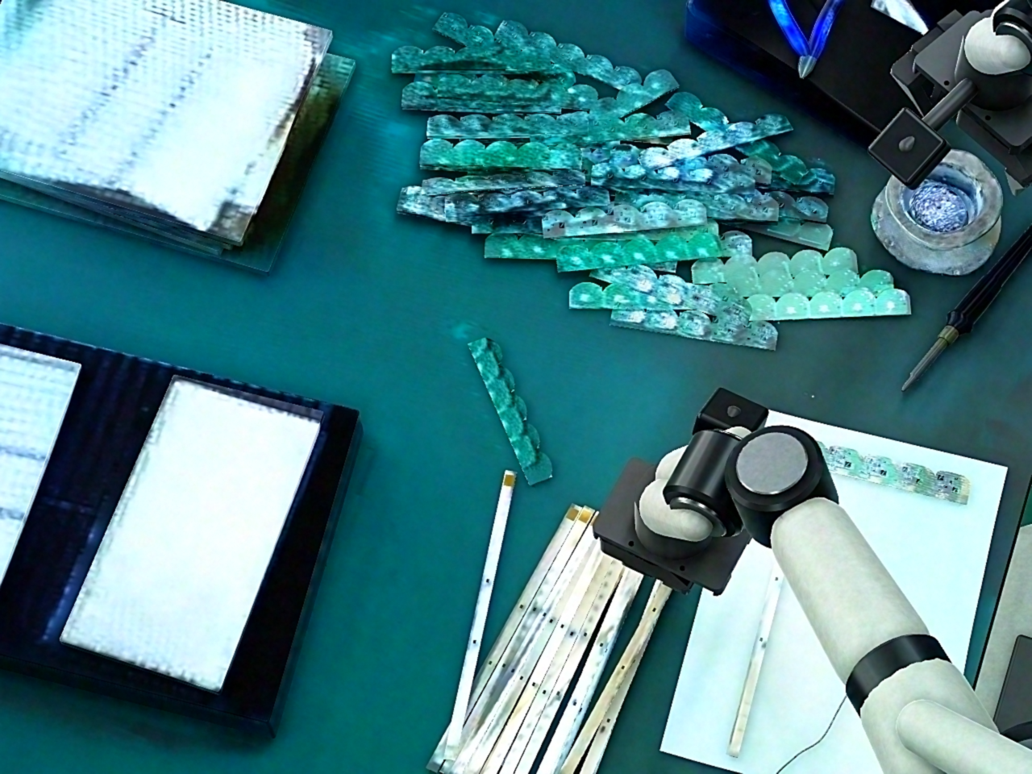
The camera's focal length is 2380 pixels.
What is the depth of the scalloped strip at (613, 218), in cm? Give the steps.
Real size ~ 13.3 cm
Edge pixels: (542, 224), (706, 211)
Size in the image = sqrt((706 - 542)**2 + (224 - 211)**2) = 165 px
Distance from the camera = focal length * real size / size in the image = 2380 * 13.3 / 165 = 191.8 cm
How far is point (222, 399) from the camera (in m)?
1.833
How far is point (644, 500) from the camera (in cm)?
160.8
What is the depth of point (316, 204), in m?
1.962
